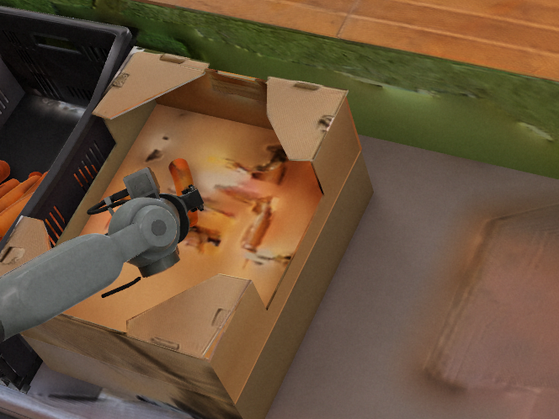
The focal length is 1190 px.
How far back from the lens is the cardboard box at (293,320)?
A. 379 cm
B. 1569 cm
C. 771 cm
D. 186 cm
D
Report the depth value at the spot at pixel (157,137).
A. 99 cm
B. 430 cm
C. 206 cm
C
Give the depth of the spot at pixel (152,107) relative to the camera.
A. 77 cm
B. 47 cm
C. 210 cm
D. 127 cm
C
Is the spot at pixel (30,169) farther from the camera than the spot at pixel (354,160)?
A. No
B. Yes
B
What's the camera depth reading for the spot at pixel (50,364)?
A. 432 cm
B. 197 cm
B
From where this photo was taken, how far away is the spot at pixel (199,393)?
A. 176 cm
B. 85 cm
A
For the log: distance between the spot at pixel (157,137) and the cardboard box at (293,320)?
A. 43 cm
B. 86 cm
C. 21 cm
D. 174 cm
A
